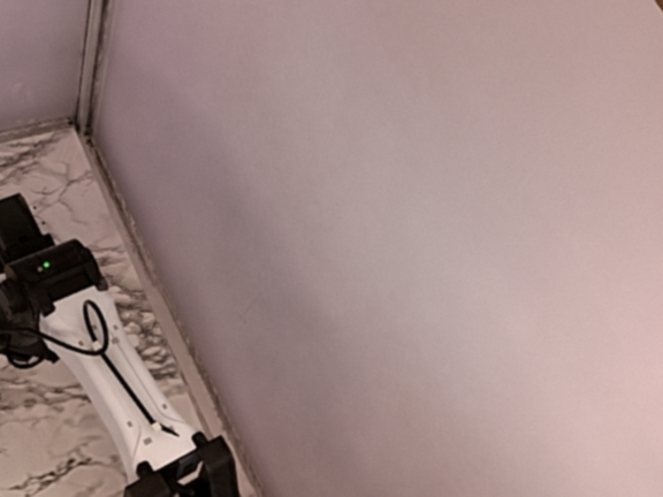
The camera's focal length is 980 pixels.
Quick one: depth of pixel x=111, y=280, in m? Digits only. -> 1.40
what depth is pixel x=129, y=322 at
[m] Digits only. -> 1.38
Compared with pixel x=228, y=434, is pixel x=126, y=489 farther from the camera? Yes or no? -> No
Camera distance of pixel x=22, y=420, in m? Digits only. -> 1.27
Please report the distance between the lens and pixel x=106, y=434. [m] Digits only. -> 1.29
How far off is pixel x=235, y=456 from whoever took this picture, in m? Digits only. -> 1.36
